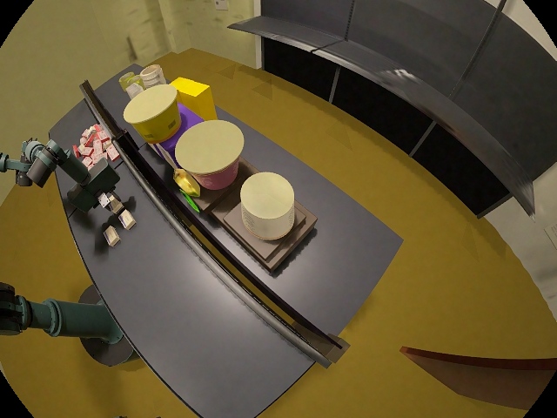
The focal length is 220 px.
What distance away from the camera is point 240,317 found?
1.609ft

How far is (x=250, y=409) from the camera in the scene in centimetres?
38.4

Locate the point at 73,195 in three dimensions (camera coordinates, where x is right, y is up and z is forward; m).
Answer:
(-0.536, 0.035, 0.403)

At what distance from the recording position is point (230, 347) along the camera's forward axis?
456 mm

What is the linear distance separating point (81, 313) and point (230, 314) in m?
0.743

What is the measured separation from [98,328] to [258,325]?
2.740ft

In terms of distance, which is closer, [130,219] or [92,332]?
[130,219]

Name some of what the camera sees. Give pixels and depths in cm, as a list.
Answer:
- brown square slab [258, 246]: 47.9 cm
- white upturned cup [258, 215]: 40.3 cm
- yellow noodle cup [157, 108]: 40.7 cm
- pink noodle cup [223, 138]: 45.9 cm

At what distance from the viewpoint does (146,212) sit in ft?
1.965

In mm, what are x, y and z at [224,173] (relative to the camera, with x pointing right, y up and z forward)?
(-117, 76, 462)

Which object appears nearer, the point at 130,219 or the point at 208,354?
the point at 208,354

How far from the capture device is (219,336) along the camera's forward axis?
467 millimetres

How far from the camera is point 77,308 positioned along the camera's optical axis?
592 mm

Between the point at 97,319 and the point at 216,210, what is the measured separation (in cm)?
84.3

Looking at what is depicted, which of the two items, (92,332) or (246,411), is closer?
(246,411)

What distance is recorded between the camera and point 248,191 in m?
0.424

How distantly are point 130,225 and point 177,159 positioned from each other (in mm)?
304

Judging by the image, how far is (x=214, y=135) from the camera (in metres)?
0.463
